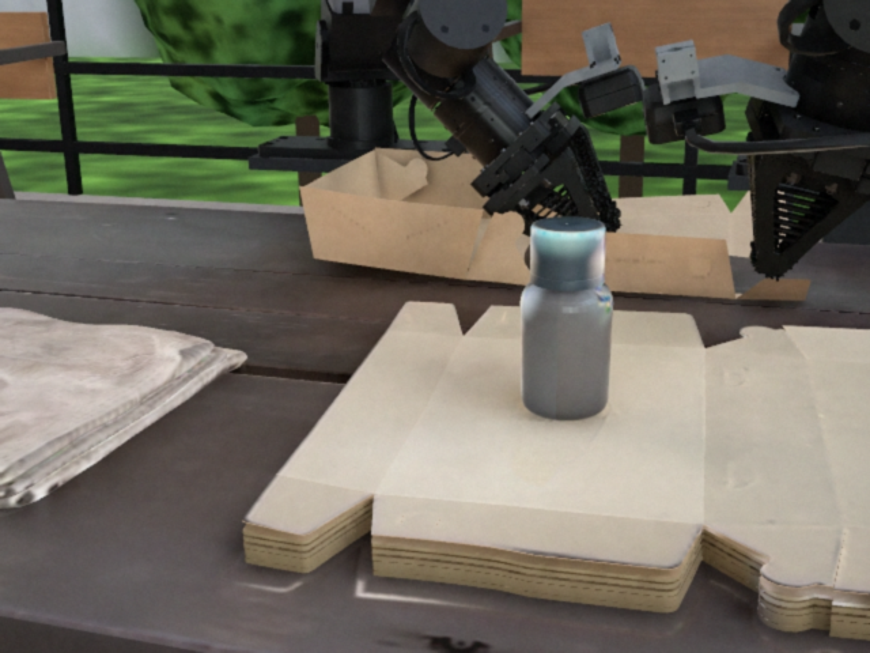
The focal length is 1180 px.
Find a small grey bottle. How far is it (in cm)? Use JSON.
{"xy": [571, 347], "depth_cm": 50.6}
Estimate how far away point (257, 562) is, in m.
0.434
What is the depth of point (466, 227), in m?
0.764
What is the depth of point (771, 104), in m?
0.628
